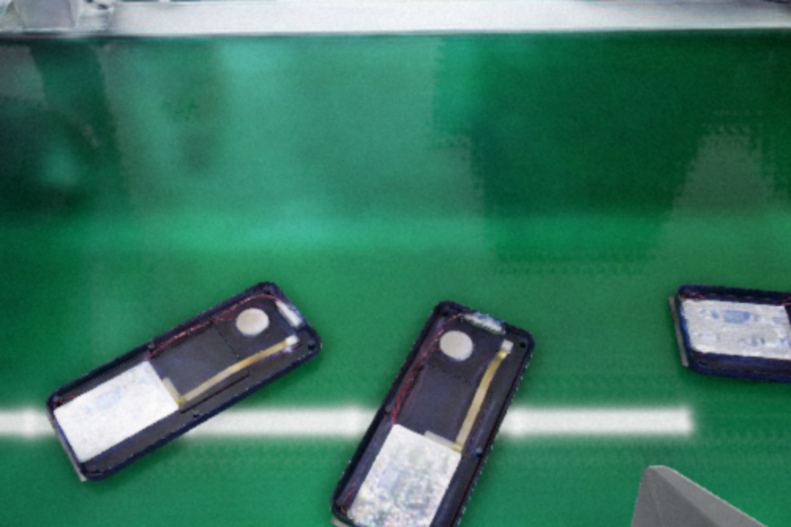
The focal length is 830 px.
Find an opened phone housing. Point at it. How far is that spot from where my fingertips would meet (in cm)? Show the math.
Where the fingertips would meet: at (301, 513), depth ≈ 11.2 cm
Opened phone housing: at (476, 362), depth ≈ 43.0 cm
Ahead = object depth - fingertip depth = 43.0 - 11.2 = 31.8 cm
Right of the fingertips ≈ 9.5 cm
Down from the fingertips ≈ 2.6 cm
Total distance = sqrt(ahead^2 + right^2 + down^2) = sqrt(31.8^2 + 9.5^2 + 2.6^2) = 33.3 cm
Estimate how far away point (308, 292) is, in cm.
46.9
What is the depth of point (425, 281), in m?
0.47
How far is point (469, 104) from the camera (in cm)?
57.4
